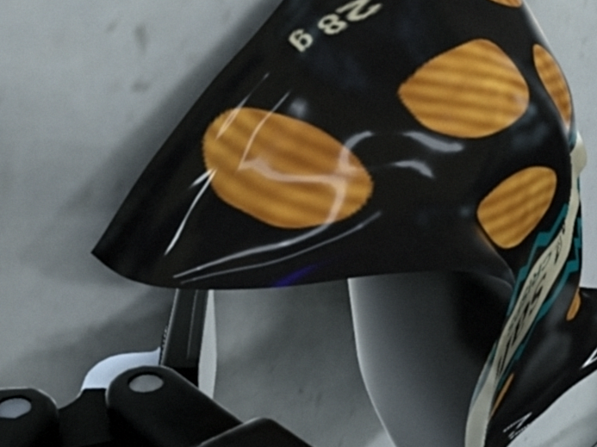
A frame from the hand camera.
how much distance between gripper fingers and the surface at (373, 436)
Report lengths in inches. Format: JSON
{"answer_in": 4.0}
